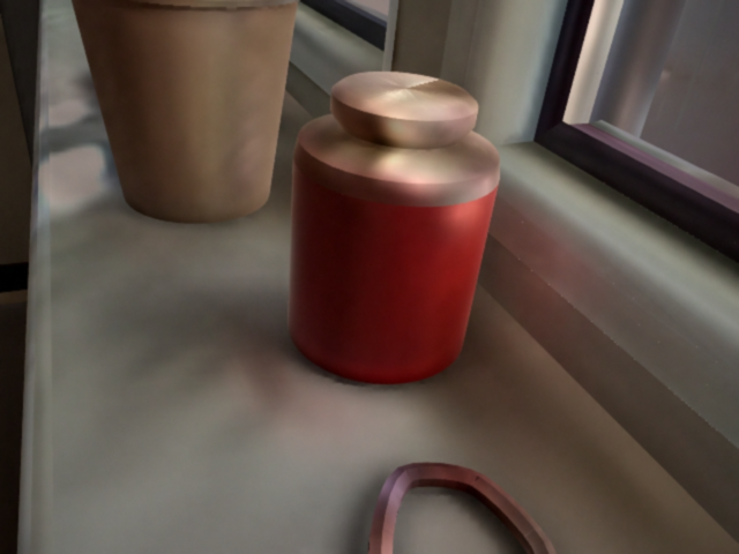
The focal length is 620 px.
Q1. Which lies at a shorter distance from the camera: pixel <672, 371> or pixel <194, 264>?
A1. pixel <672, 371>

Q2. Which lies at a shorter distance from the camera: pixel <230, 271> or pixel <176, 493>?
A2. pixel <176, 493>

Q3. Which lies at a shorter distance from the camera: pixel <23, 358> or the small red jar at <383, 297>?
A3. small red jar at <383, 297>

Q4. Which lies at a shorter distance from the camera: pixel <162, 356> or pixel <483, 528>?
A4. pixel <483, 528>

Q5. Q: distance between pixel <23, 358> and the small red jar at <383, 297>? (Unit: mm) Digits only.
A5. 347

